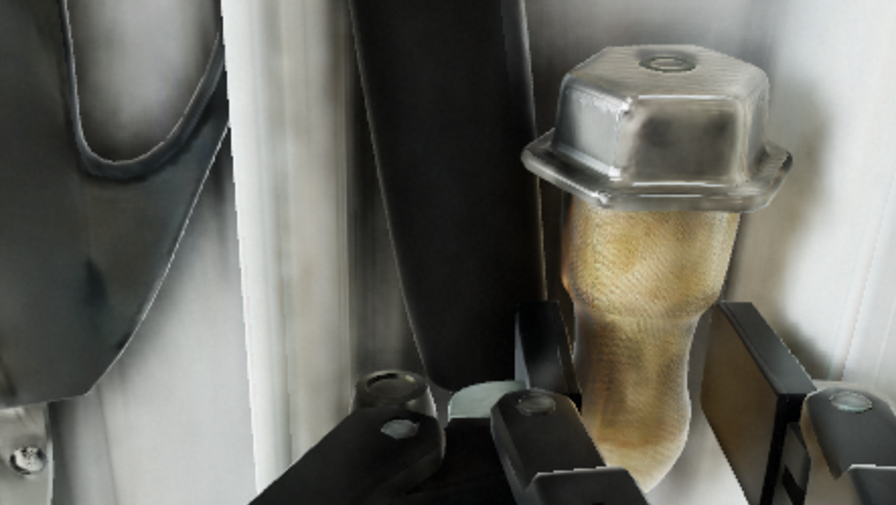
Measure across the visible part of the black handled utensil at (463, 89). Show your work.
Real size ≈ 2.8 cm
Edges: (365, 104), (530, 80)
Size in the image = √((530 - 365)² + (104 - 80)²) = 167 px
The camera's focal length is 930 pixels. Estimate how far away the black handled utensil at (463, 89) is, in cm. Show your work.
Depth = focal length × real size / size in the image = 930 × 2.8 / 167 = 15.6 cm
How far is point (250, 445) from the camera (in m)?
0.202
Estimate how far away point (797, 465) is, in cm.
12.8
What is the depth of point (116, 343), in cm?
17.9
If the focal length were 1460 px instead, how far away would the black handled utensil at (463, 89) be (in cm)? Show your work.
Depth = focal length × real size / size in the image = 1460 × 2.8 / 167 = 24.5 cm
